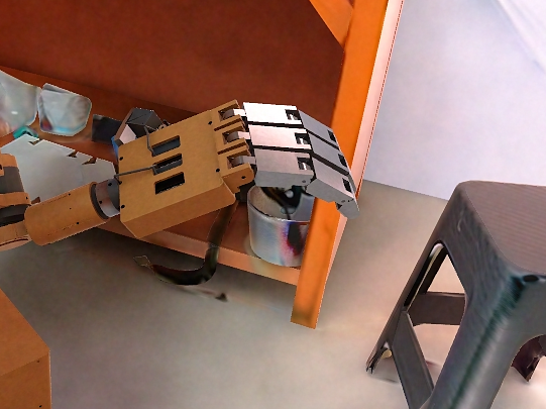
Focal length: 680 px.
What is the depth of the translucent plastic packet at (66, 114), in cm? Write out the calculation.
True size ~ 14.1 cm
Opposite edges: (37, 104), (86, 121)
Size in pixels = sqrt((86 - 37)**2 + (121 - 104)**2) = 52 px
Distance = focal length * true size / size in pixels = 680 * 14.1 / 52 = 184.4 cm
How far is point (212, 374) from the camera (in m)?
1.43
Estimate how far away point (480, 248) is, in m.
1.10
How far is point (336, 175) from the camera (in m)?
0.78
